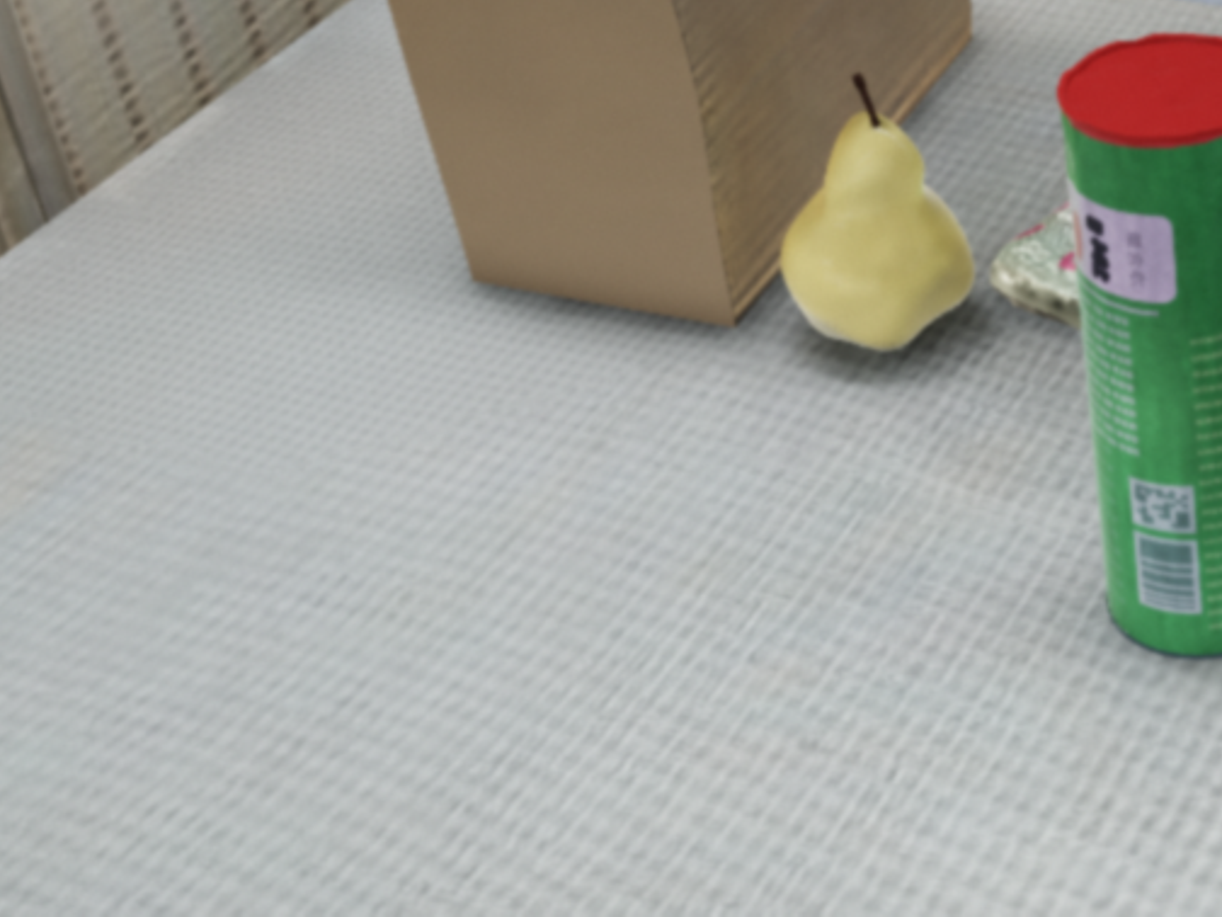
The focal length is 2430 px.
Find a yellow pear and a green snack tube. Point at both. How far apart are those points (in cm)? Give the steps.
Yellow pear: at (888, 282), depth ≈ 95.9 cm
Green snack tube: at (1203, 260), depth ≈ 73.0 cm
Gap in the image plane ≈ 9.4 cm
Depth gap = 95.9 − 73.0 = 22.9 cm
Straight-line distance = √(gap in the image plane² + depth gap²) = √(9.4² + 22.9²) = 24.8 cm
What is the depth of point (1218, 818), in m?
0.753
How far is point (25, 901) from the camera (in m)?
0.788
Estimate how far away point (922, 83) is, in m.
1.176
